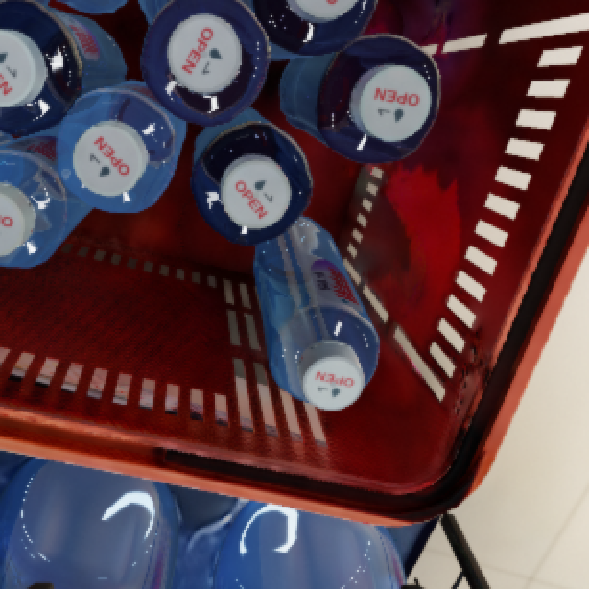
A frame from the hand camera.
Of the two, the water bottle at 231,183 and pixel 338,215, the one nearest the camera is the water bottle at 231,183.
The camera depth at pixel 503,62 is 40 cm.
When pixel 563,290 and pixel 413,235 are compared by camera distance, the farther is pixel 413,235.
The range from the camera to pixel 365,499 is 37 cm.
Relative to the camera, pixel 580,158 sits at a depth of 32 cm.
